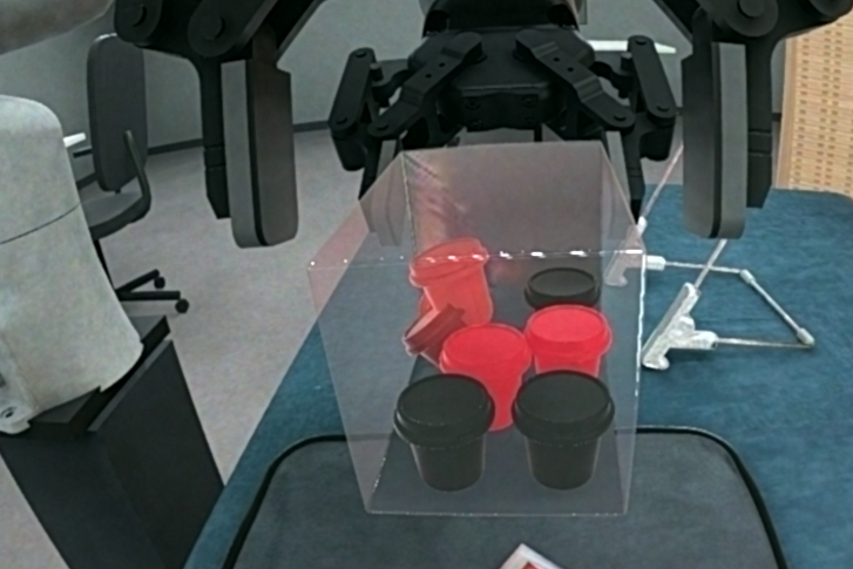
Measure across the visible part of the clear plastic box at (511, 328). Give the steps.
Actual size ≈ 7.4 cm
Opposite edges: (320, 328), (644, 328)
Size in the image = 644 - 320 = 324 px
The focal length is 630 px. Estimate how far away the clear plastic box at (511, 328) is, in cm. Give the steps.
Depth = focal length · actual size / size in the image = 630 · 7.4 / 324 = 14.4 cm
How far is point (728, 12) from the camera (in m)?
0.09
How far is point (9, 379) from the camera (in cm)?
41.7
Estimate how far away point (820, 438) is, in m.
0.36
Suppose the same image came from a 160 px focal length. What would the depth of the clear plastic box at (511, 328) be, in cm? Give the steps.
Depth = focal length · actual size / size in the image = 160 · 7.4 / 324 = 3.7 cm
